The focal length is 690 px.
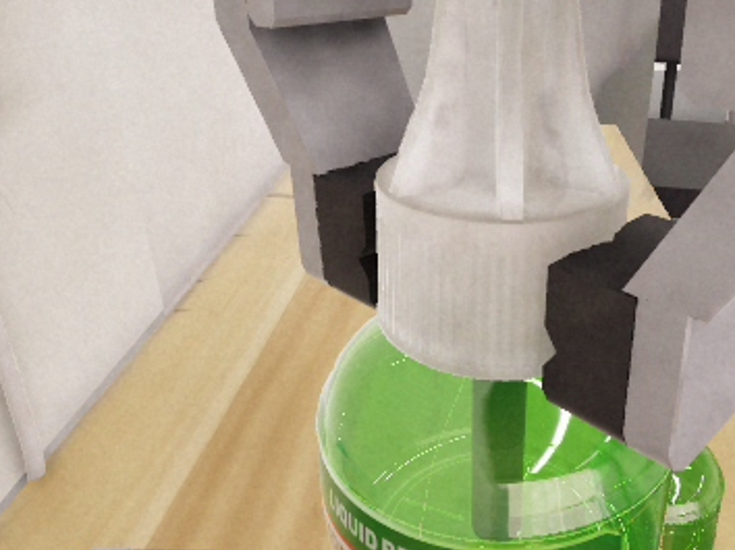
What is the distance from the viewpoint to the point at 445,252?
0.214 ft

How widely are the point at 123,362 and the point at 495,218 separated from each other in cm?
33.7

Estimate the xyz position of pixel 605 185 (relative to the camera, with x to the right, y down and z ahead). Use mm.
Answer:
(24, -9, 66)

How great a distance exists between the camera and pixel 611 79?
0.95 metres

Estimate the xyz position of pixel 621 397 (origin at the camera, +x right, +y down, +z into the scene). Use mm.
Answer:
(23, 11, 60)

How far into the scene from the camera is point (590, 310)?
59 millimetres

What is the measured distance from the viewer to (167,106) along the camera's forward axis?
411mm

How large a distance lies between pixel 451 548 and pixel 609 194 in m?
0.04

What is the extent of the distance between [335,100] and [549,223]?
3.8 cm

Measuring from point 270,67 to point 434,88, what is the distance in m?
0.03

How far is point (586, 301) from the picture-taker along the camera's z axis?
5.9 centimetres

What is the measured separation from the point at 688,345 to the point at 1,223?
0.28m

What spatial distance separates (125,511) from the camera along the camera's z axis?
0.28 metres

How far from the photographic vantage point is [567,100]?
0.07 m

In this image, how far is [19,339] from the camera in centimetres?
29.7

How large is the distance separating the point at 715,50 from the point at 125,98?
1.190ft

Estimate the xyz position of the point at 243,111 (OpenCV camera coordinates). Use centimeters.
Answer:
(-8.5, -12.3, 52.8)

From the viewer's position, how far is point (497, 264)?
6.4 centimetres
